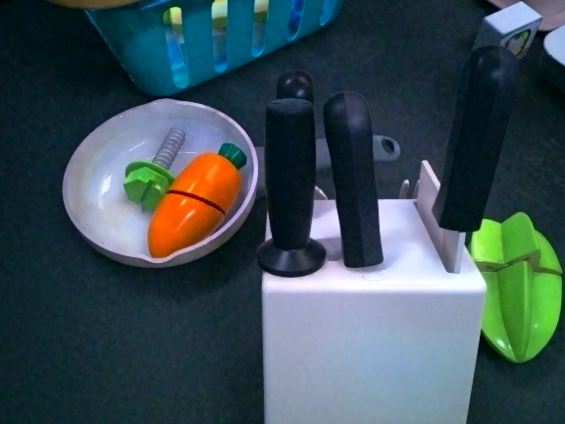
Input: From the camera, how far is the point at 100,300?
Options: 31.1 cm | 15.9 cm
Output: 31.1 cm
Input: Check: the toy sharpening steel seen at 293,255 nearer than 40 cm to camera?
Options: Yes | No
Output: Yes
Input: For this image, determine the depth of the toy knife seen at 478,152.
Options: 10.0 cm | 14.8 cm
Output: 14.8 cm
